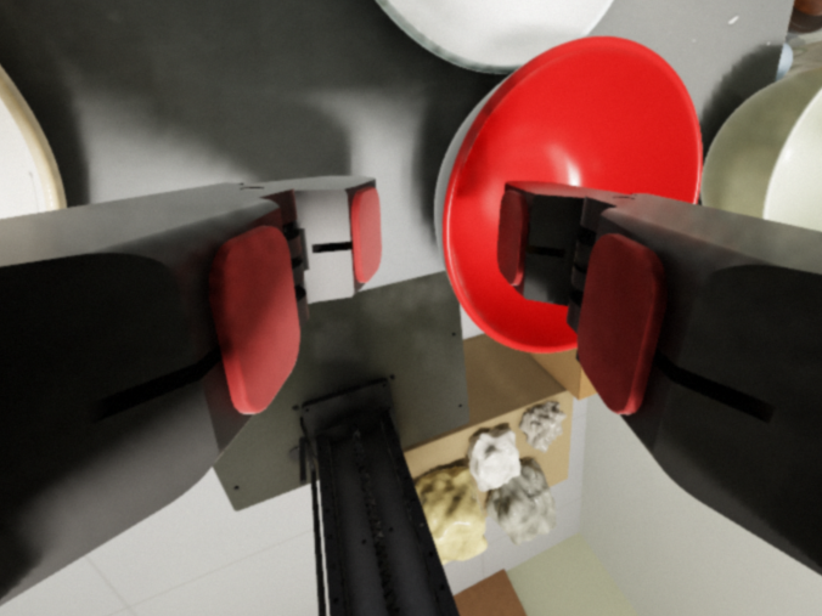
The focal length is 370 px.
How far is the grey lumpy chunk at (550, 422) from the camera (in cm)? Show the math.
Physical size ~ 11.9 cm
Endpoints: (526, 437), (565, 414)
Size in the image = sqrt((565 - 526)**2 + (437 - 414)**2) = 45 px
Distance from the camera = focal length * physical size / size in the image = 370 * 11.9 / 45 = 97.8 cm
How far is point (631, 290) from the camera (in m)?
0.068
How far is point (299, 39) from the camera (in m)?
0.186
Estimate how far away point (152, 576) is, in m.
1.169
